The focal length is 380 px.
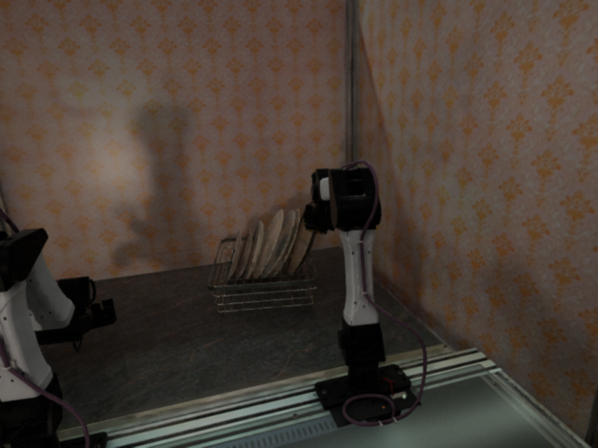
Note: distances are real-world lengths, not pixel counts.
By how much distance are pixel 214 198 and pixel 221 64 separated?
465 mm

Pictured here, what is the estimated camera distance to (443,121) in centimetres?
94.7

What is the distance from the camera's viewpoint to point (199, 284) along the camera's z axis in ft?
4.28

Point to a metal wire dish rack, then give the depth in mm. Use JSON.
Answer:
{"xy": [269, 285], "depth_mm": 1044}

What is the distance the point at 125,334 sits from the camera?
1.03 m

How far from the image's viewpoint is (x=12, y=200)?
4.008 ft

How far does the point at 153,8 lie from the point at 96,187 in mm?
602

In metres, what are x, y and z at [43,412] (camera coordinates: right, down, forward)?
(-0.418, 0.309, 0.616)

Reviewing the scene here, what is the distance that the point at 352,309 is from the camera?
758 millimetres

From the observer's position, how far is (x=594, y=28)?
22.71 inches

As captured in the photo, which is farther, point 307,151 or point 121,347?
point 307,151

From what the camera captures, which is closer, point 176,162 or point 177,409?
point 177,409

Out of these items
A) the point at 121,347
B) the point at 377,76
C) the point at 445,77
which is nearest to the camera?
the point at 445,77

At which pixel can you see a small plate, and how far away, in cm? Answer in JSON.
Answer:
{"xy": [247, 250], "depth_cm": 121.5}

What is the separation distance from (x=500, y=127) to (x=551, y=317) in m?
0.39

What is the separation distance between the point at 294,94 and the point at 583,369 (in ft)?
3.73

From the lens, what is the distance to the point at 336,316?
42.53 inches

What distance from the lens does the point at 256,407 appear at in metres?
0.77

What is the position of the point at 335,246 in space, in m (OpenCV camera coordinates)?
(0.153, 0.094, 1.590)
